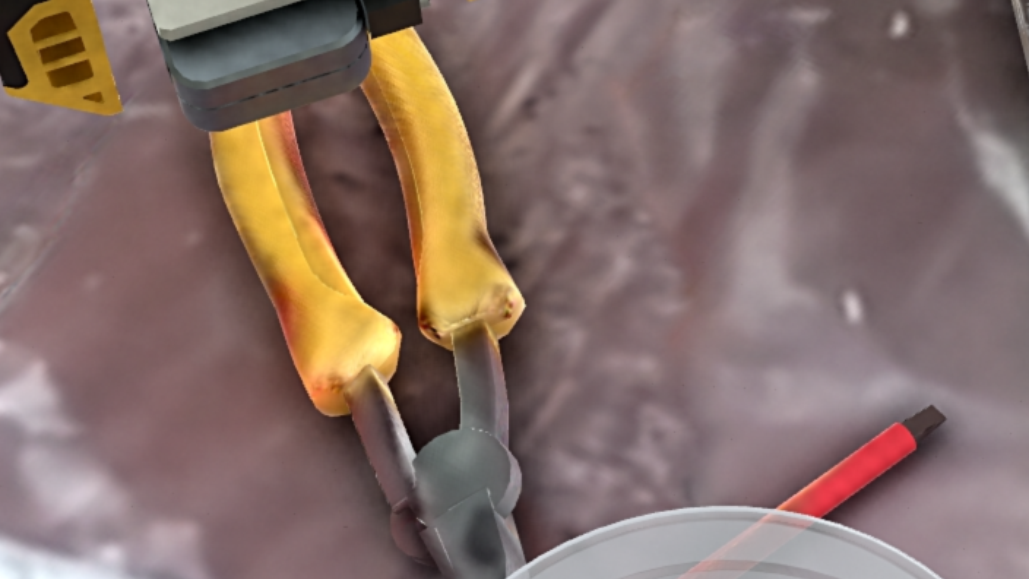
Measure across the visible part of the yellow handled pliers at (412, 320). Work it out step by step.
Real size: about 5.5 cm
Opposite edges: (298, 370), (511, 278)
Apparent size = sqrt((511 - 298)^2 + (370 - 278)^2) = 232 px
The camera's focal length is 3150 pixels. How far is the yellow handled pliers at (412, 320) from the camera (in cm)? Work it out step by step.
Distance from the camera = focal length * real size / apparent size = 3150 * 5.5 / 232 = 74.7 cm
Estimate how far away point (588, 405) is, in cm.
75.4
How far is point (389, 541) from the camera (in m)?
0.747
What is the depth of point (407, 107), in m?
0.791
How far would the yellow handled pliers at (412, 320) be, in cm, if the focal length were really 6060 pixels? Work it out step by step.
Distance from the camera = focal length * real size / apparent size = 6060 * 5.5 / 232 = 143.7 cm
